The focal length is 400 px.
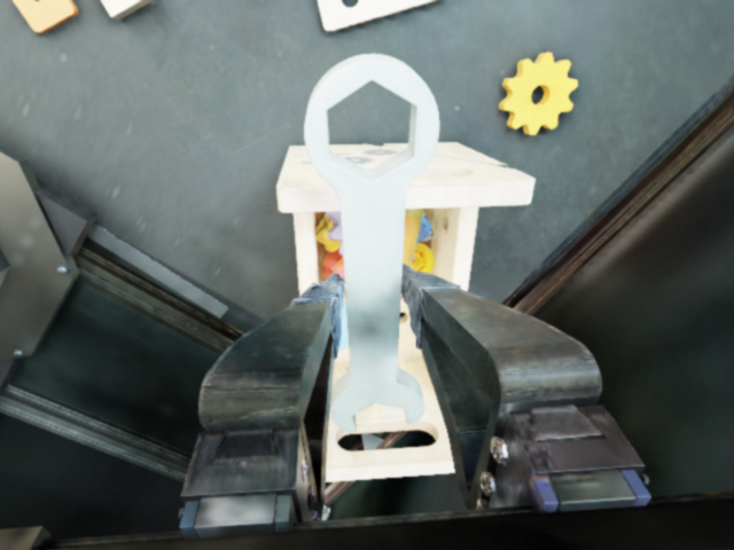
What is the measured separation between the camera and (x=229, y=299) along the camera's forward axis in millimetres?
348

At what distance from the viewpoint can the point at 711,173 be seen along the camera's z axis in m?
0.318

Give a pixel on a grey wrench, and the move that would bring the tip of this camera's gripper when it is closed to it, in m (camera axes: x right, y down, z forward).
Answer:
[374,342], offset (0.001, 0.026, 0.006)

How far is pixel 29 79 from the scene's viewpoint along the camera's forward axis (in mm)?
259

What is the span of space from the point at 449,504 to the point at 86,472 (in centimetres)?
36.5

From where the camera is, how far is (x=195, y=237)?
0.320 meters

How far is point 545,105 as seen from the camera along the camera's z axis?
0.299m

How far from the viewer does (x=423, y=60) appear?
285mm

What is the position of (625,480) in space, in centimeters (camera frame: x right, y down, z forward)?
(4.1, 3.3, 6.7)

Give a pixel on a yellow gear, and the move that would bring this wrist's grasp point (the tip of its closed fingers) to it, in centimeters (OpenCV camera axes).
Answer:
(536, 71), offset (11.7, -14.5, 13.6)

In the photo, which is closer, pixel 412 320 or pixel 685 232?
pixel 412 320

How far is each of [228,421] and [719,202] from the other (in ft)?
1.192

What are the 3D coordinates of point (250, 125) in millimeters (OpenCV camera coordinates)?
(-86, -110, 289)

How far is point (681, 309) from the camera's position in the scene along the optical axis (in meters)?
0.277

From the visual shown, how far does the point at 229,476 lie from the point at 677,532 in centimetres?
7.0

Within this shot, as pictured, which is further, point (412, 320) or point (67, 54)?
point (67, 54)

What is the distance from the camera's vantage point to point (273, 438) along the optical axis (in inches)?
2.94

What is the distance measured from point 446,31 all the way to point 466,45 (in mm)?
17

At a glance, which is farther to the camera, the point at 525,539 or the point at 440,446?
the point at 440,446
